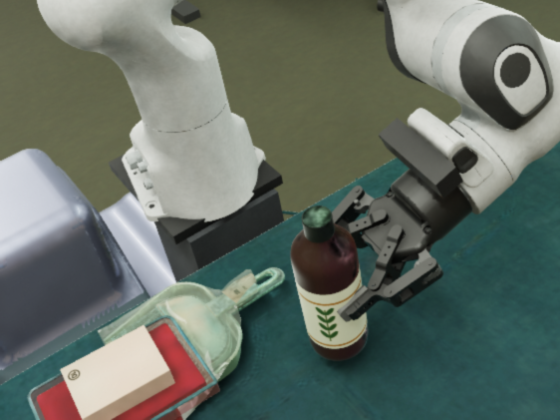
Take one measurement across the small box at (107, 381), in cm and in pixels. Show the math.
Physical span: about 7.1 cm
Opposite edges: (73, 400), (161, 354)
Apparent span = sqrt((161 - 73)^2 + (400 - 354)^2) = 99 px
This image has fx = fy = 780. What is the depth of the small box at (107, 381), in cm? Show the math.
Distance = focal length * physical span / apparent span = 780 * 7.1 / 99 = 55.9 cm
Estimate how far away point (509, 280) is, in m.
0.905
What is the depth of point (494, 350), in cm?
83.8
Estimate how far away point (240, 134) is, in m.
1.030
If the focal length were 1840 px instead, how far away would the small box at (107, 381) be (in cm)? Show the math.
Distance = focal length * physical span / apparent span = 1840 * 7.1 / 99 = 132.0 cm
